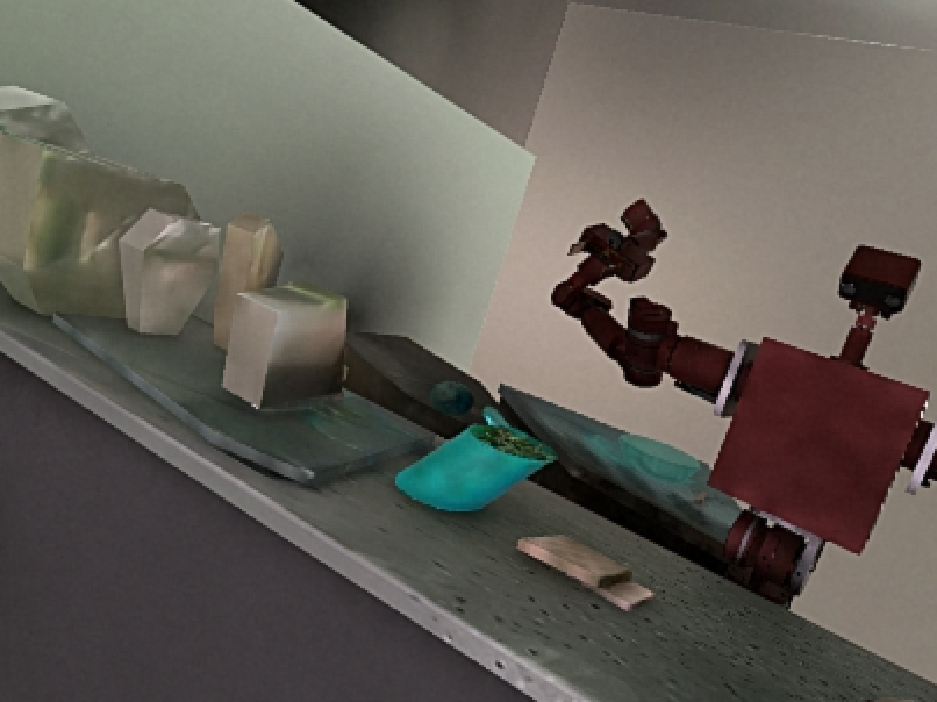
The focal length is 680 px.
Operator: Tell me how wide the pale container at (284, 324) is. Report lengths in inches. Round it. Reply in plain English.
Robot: Probably around 7 inches.
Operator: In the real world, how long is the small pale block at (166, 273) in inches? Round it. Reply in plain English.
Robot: My estimate is 9 inches.
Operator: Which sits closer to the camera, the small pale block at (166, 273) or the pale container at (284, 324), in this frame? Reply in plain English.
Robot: That's the pale container.
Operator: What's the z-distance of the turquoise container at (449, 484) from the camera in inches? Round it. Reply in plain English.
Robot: Close to 39 inches.
